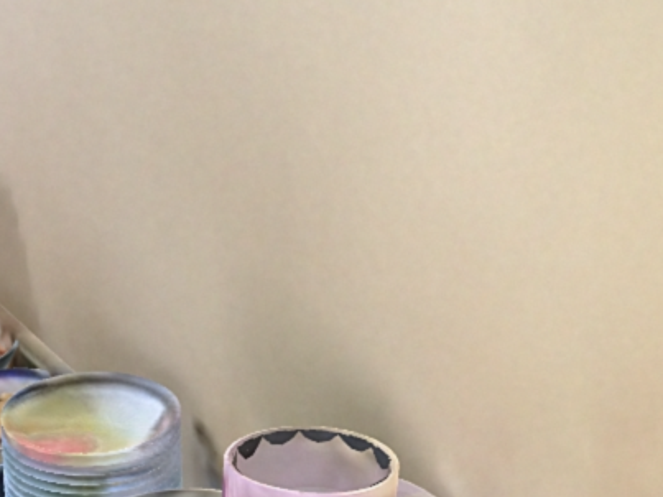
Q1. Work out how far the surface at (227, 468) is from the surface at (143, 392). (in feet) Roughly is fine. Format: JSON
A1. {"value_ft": 1}

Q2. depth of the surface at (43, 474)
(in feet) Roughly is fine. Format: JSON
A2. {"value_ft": 4}

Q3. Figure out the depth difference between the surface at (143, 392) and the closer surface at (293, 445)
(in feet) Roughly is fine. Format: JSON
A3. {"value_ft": 1}

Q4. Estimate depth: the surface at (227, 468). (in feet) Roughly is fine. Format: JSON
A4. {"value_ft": 3}

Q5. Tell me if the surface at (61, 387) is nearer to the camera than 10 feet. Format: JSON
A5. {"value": true}

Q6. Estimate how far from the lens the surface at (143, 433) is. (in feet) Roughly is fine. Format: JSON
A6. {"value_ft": 4}

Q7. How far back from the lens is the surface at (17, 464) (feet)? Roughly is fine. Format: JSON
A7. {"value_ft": 4}

